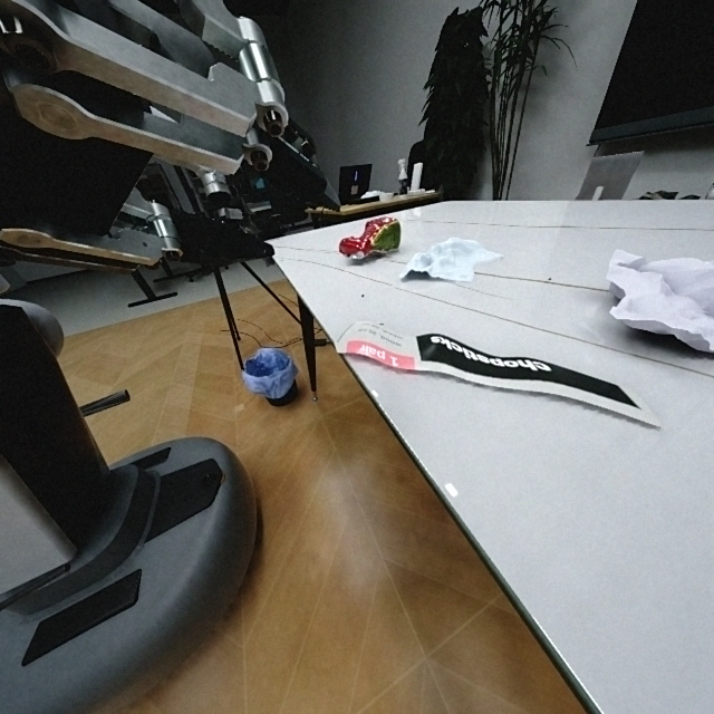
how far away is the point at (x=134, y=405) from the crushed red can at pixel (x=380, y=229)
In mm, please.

1754 mm

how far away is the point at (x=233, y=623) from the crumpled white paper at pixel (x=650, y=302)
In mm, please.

1016 mm

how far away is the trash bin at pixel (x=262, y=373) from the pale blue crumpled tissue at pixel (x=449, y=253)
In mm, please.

1135 mm

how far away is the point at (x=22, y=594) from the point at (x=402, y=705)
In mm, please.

729 mm

